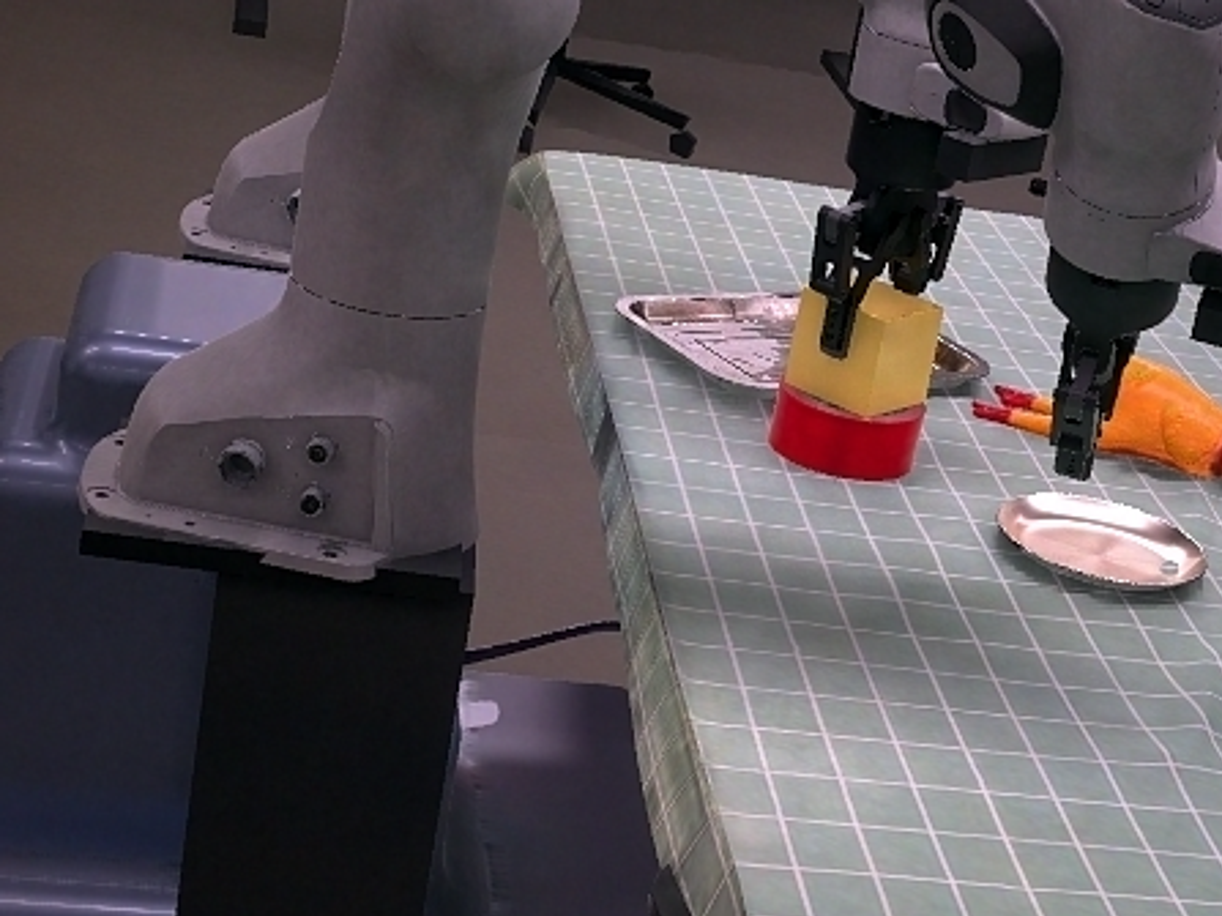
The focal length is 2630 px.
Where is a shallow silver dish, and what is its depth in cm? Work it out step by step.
Pixel: (1094, 531)
Edge pixels: (995, 516), (1205, 568)
Size in pixels = sqrt((1205 - 995)**2 + (568 - 516)**2) = 216 px
True size ~ 14.0 cm
Distance = focal length * true size / size in pixels = 2630 * 14.0 / 216 = 170.5 cm
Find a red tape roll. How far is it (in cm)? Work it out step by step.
Pixel: (865, 455)
Edge pixels: (771, 418), (915, 447)
Size in pixels = sqrt((915 - 771)**2 + (447 - 418)**2) = 147 px
True size ~ 9.9 cm
Distance = focal length * true size / size in pixels = 2630 * 9.9 / 147 = 177.1 cm
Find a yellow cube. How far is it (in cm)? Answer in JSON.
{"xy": [878, 343], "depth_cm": 172.2}
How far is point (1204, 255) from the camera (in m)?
1.385
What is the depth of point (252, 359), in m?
1.438
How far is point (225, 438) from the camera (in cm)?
143.1
